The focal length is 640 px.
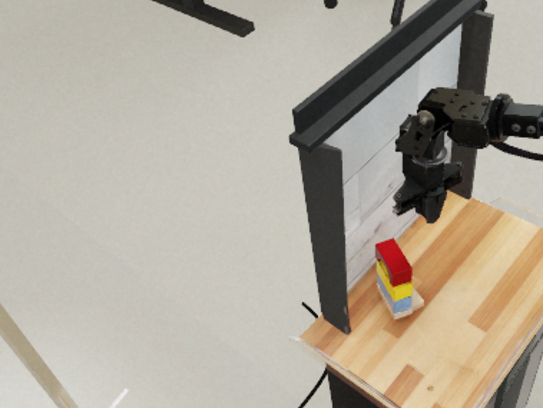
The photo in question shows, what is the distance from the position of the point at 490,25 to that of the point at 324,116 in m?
0.300

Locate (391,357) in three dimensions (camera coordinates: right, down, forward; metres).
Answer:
(0.171, 0.216, 0.904)

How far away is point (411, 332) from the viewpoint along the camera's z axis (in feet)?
3.039

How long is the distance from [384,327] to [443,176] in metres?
0.289

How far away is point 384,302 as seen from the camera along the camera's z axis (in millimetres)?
967

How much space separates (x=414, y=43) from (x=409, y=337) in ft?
1.362

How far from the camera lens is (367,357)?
35.82 inches

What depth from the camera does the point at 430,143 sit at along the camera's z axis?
69.5 cm

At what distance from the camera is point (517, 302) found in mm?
935

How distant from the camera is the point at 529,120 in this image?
60.1 cm

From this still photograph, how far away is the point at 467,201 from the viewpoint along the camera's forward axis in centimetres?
108.3

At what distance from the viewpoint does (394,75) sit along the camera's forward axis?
2.480ft

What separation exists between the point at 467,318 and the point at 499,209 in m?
0.226

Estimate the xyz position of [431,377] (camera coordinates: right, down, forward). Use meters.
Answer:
(0.221, 0.237, 0.876)
